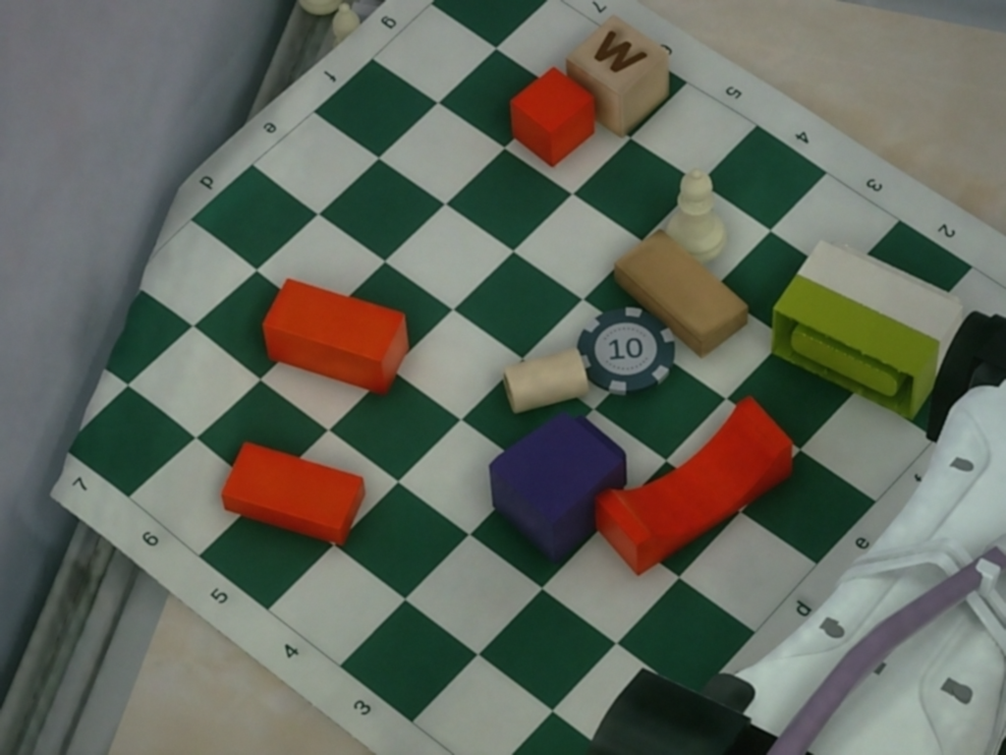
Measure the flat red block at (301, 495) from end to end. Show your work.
True size ≈ 5.2 cm
Edge pixels: (230, 474), (357, 512)
Apparent size = √((357 − 230)² + (512 − 474)²) = 133 px
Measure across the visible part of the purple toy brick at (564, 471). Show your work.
True size ≈ 5.1 cm
Edge pixels: (513, 526), (602, 431)
Apparent size = √((602 − 513)² + (526 − 431)²) = 130 px
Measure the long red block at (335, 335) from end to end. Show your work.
True size ≈ 5.8 cm
Edge pixels: (267, 314), (404, 357)
Apparent size = √((404 − 267)² + (357 − 314)²) = 144 px
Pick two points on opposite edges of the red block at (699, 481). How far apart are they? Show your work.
True size ≈ 8.0 cm
Edge pixels: (608, 542), (779, 428)
Apparent size = √((779 − 608)² + (542 − 428)²) = 206 px
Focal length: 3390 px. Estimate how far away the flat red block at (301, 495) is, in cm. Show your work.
Distance from the camera = focal length × true size / apparent size = 3390 × 5.2 / 133 = 132.5 cm
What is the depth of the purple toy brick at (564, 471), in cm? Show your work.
Distance from the camera = focal length × true size / apparent size = 3390 × 5.1 / 130 = 133.0 cm
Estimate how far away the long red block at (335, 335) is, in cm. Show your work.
Distance from the camera = focal length × true size / apparent size = 3390 × 5.8 / 144 = 136.5 cm
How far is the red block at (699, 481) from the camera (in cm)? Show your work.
Distance from the camera = focal length × true size / apparent size = 3390 × 8.0 / 206 = 131.7 cm
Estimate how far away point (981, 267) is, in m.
1.38
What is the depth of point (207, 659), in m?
1.30
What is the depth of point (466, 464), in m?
1.34
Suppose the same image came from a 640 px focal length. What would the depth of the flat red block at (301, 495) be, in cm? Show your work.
Distance from the camera = focal length × true size / apparent size = 640 × 5.2 / 133 = 25.0 cm
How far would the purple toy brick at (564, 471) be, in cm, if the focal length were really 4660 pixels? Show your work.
Distance from the camera = focal length × true size / apparent size = 4660 × 5.1 / 130 = 182.8 cm
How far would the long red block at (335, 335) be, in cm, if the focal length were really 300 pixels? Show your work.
Distance from the camera = focal length × true size / apparent size = 300 × 5.8 / 144 = 12.1 cm
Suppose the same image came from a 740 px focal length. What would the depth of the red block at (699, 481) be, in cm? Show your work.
Distance from the camera = focal length × true size / apparent size = 740 × 8.0 / 206 = 28.7 cm
